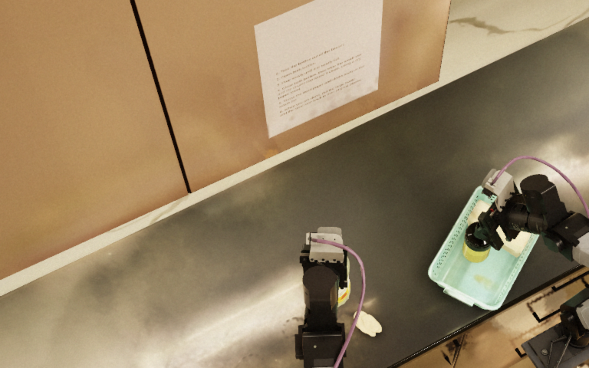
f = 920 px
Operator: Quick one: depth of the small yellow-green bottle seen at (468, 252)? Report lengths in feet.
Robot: 6.8 ft
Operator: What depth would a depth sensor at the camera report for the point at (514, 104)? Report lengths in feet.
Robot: 7.6 ft
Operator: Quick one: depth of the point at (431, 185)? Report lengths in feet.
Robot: 7.3 ft
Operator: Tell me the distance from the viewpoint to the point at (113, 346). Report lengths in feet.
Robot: 6.7 ft
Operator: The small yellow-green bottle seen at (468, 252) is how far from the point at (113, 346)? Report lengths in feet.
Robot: 2.7 ft
